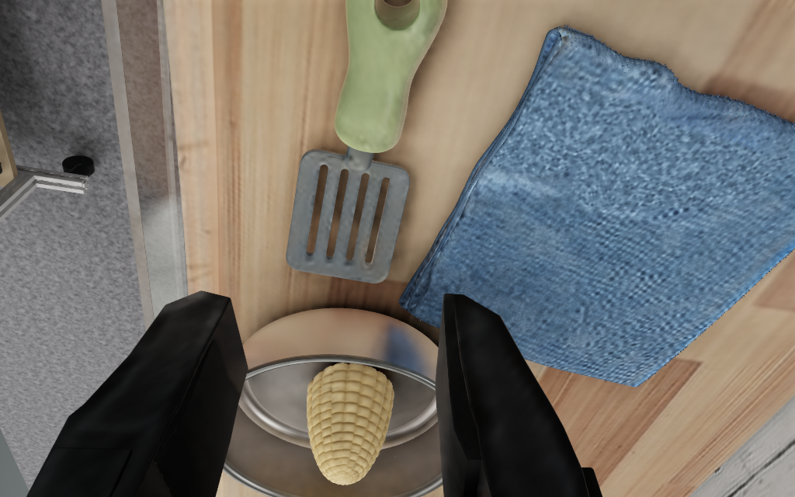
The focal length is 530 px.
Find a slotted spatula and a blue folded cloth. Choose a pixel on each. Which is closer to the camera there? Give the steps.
Slotted spatula: at (366, 95), depth ≈ 12.3 cm
Blue folded cloth: at (584, 267), depth ≈ 17.1 cm
Compare the depths: 12.3 < 17.1
Answer: slotted spatula
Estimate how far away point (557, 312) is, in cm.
18.1
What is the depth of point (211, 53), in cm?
13.6
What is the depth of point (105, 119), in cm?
78.1
